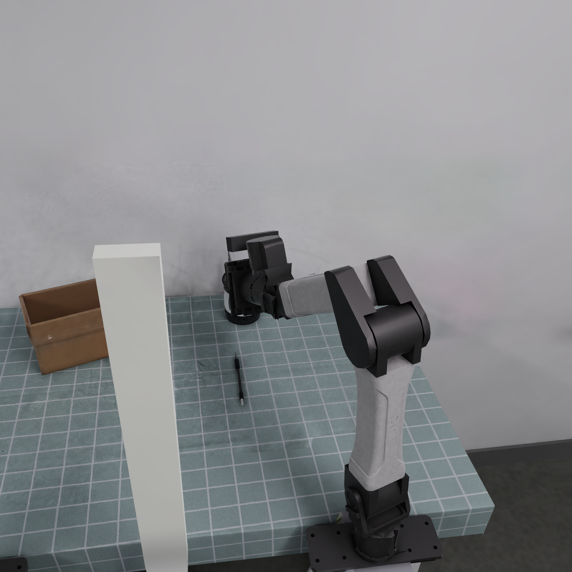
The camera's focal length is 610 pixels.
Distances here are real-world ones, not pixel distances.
Distance from the spot at (87, 532) to the spot at (89, 67)? Tell me briefly. It's about 0.779 metres.
Is the spot at (512, 235) less than 2 metres from the camera? (yes/no) Yes
Tell me the distance between the camera and the spot at (463, 355). Tell me briefly. 1.677 metres.
what is distance of the spot at (97, 475) to the camera
Tell me briefly. Depth: 1.009 metres.
Less than 0.4 metres from the camera: is that where the spot at (87, 532) is? (yes/no) No
Need depth of the spot at (89, 67) from the camera. Tell me briefly. Roughly 1.079 metres.
Out of the spot at (218, 116) and the spot at (479, 455), which one is the farther away? Tell me briefly. That's the spot at (479, 455).
Compute the norm of the vector from the spot at (97, 475) to the spot at (479, 455). Tell me briefly. About 1.332 metres.
